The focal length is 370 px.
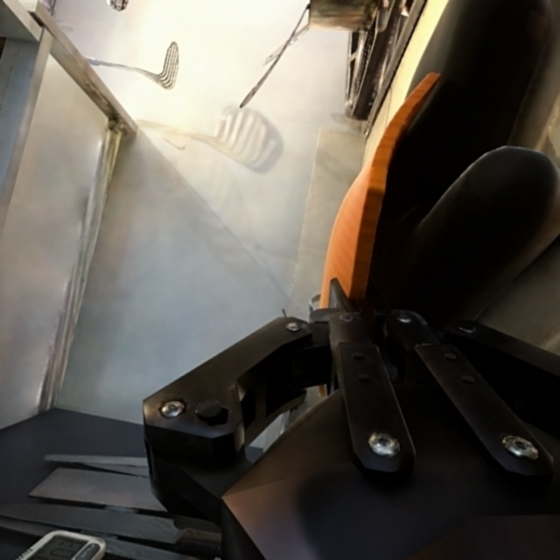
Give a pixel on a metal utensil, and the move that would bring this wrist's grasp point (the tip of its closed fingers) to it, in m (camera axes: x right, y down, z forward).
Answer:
(261, 81), offset (-0.059, -0.297, 0.367)

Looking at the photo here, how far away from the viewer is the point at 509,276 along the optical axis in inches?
6.01

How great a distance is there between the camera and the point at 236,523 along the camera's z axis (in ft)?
0.209

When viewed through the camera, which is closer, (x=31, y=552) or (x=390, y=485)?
(x=390, y=485)

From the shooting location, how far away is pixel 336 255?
6.81 inches

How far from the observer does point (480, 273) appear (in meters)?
0.146

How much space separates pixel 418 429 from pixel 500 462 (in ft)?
0.051

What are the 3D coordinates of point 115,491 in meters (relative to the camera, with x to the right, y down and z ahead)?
(-0.207, 0.265, 0.462)

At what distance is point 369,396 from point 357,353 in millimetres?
16

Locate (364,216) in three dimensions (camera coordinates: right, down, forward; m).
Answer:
(0.029, -0.022, 0.128)

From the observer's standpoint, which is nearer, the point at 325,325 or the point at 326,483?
the point at 326,483

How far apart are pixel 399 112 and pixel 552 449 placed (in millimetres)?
131

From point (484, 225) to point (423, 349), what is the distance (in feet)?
0.194

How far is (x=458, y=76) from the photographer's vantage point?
0.174m

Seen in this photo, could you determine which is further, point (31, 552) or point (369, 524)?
point (31, 552)

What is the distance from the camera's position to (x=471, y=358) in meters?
0.115

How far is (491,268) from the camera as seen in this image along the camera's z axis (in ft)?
0.468

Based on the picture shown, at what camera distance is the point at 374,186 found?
12.5 centimetres
